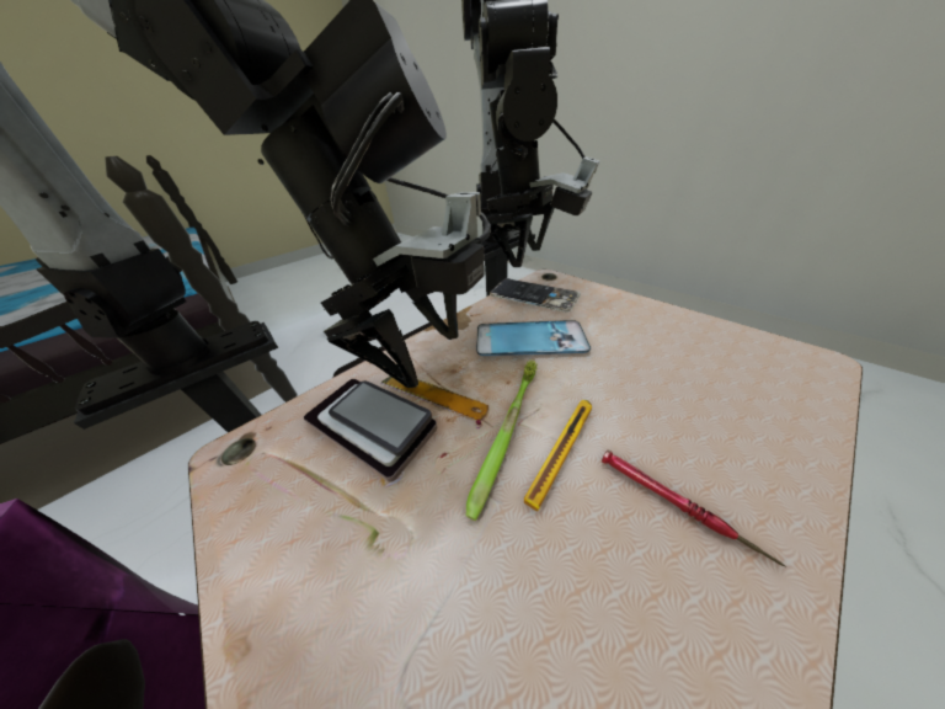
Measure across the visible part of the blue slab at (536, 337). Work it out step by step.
Actual span ≈ 15.4 cm
Endpoints: (477, 340), (585, 336)
Span in pixels = sqrt((585 - 477)^2 + (340 - 336)^2) = 108 px
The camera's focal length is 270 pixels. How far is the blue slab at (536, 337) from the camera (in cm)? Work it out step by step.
Depth = focal length * actual span / span in pixels = 270 * 15.4 / 108 = 38.5 cm
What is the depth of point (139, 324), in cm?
32.2
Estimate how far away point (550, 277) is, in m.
0.543
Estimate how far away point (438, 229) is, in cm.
21.6
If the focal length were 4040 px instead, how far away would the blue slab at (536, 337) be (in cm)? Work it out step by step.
Depth = focal length * actual span / span in pixels = 4040 * 15.4 / 108 = 576.1 cm
